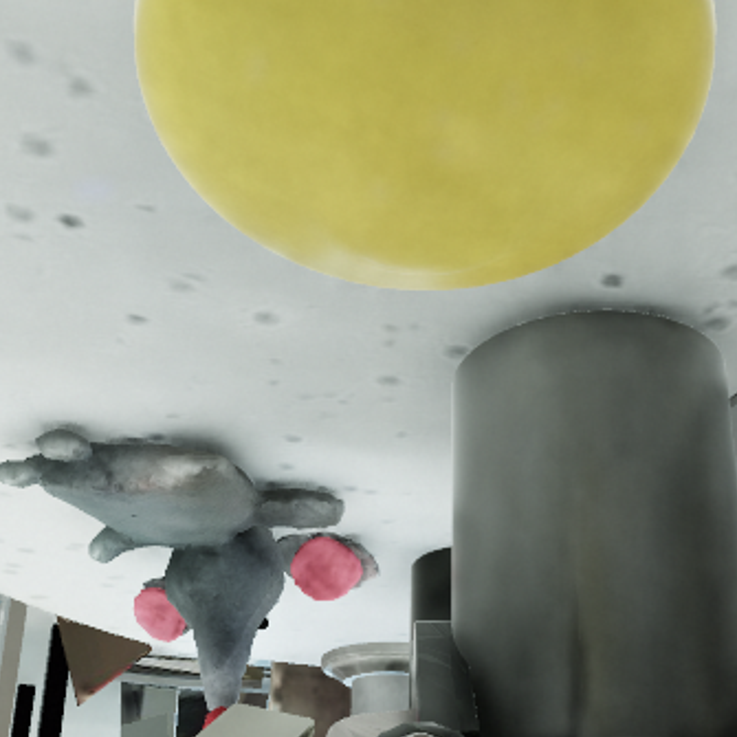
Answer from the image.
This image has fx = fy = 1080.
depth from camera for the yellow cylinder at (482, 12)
Around 5.4 centimeters
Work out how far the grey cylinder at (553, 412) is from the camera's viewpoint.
Around 15.0 centimeters
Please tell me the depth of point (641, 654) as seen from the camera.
Around 13.1 centimeters
